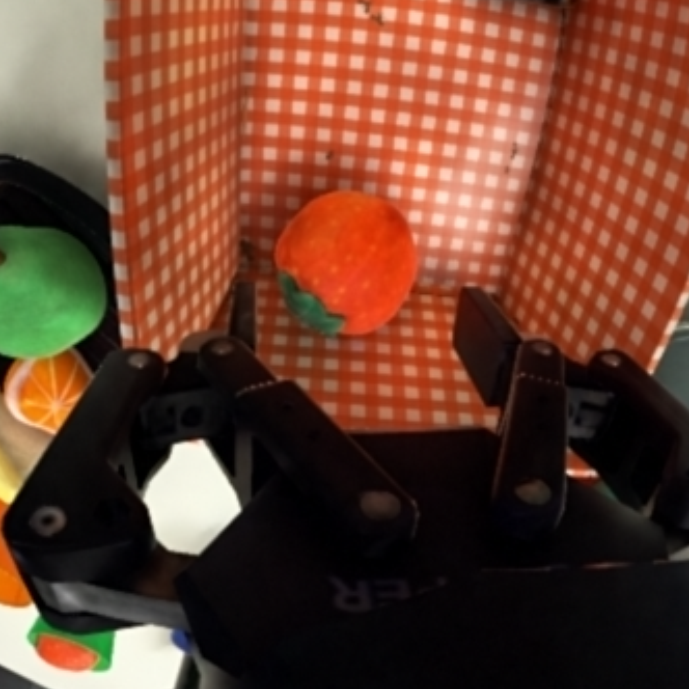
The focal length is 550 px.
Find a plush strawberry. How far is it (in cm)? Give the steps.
Location: (372, 256)
Edges: (335, 191), (357, 333)
Apparent size = √((357 - 335)² + (333 - 191)²) = 144 px
True size ≈ 5.5 cm
Depth = focal length · true size / apparent size = 550 · 5.5 / 144 = 21.0 cm
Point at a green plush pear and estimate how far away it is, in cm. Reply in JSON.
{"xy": [38, 272], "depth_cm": 19.6}
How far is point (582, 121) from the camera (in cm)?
18.2
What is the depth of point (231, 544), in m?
0.08
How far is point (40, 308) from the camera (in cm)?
20.3
